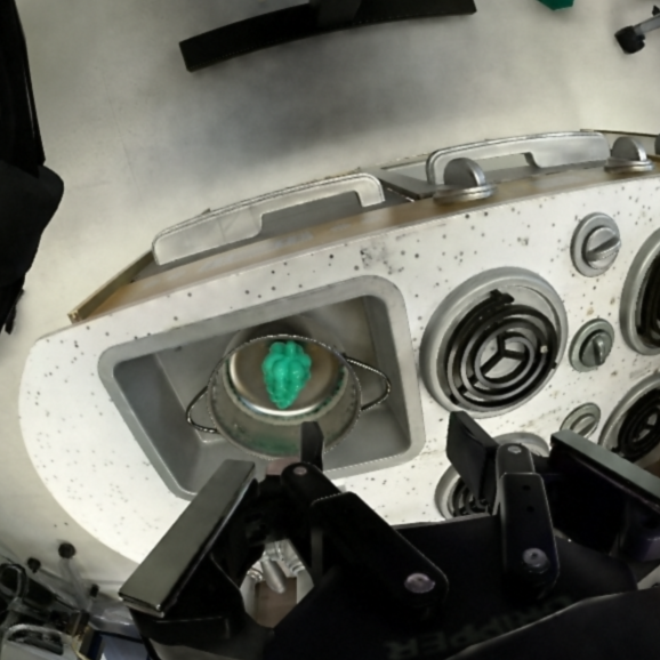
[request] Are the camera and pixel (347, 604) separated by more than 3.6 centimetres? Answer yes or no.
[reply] yes
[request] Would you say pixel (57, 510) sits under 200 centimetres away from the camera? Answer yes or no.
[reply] yes
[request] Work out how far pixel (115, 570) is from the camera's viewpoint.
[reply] ~136.6 centimetres
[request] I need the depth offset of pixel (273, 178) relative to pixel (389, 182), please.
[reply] ~30.9 centimetres
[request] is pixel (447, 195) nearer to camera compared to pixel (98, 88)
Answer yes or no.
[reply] yes
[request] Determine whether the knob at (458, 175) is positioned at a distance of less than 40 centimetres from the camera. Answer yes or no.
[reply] yes
